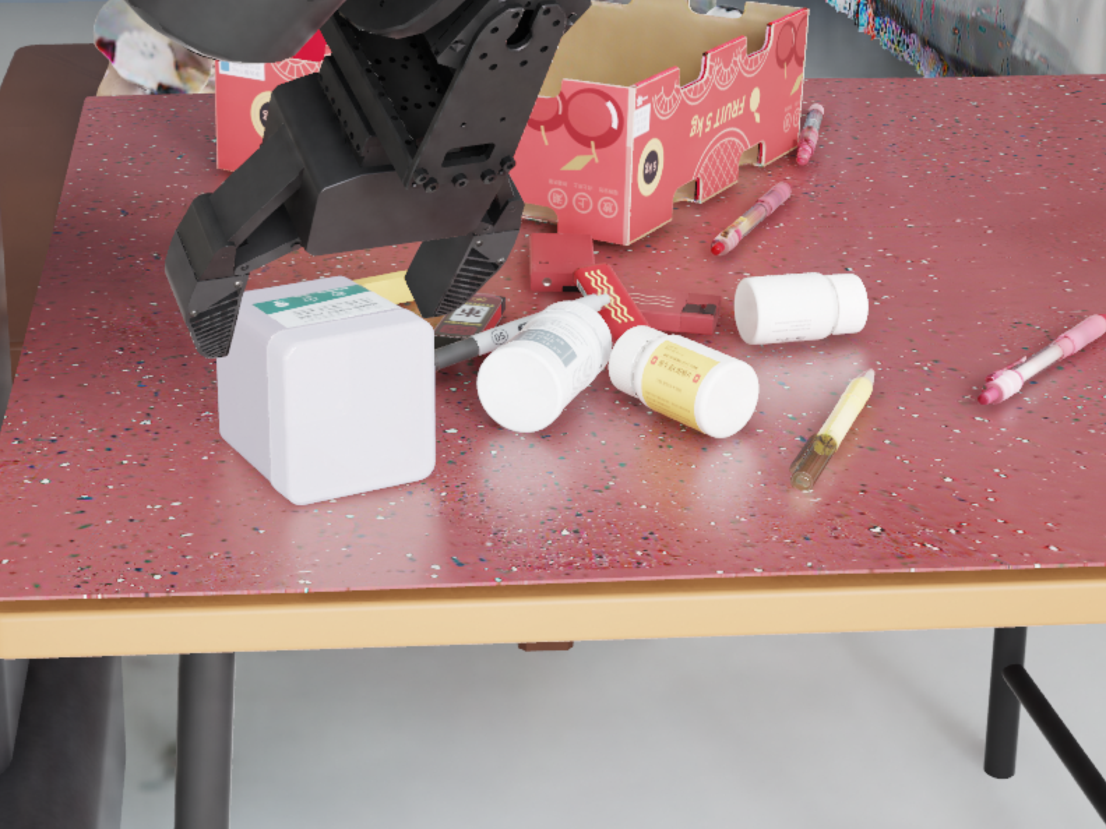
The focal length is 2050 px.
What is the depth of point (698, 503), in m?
0.851
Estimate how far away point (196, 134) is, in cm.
140.4
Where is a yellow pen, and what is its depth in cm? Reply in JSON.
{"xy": [853, 394], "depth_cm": 93.7}
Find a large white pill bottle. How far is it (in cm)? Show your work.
Position in the image: (550, 381)
Edge pixels: (509, 340), (570, 401)
Apparent span = sqrt((570 - 509)^2 + (401 - 340)^2) = 86 px
True span ≈ 3.9 cm
Depth = focal length * true span / apparent span = 2050 * 3.9 / 86 = 93.0 cm
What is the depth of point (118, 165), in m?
1.337
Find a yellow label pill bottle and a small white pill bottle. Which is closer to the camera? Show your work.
Yellow label pill bottle: at (712, 406), depth ≈ 90.6 cm
Small white pill bottle: at (799, 300), depth ≈ 101.0 cm
Comparison: 90.6 < 101.0
Answer: yellow label pill bottle
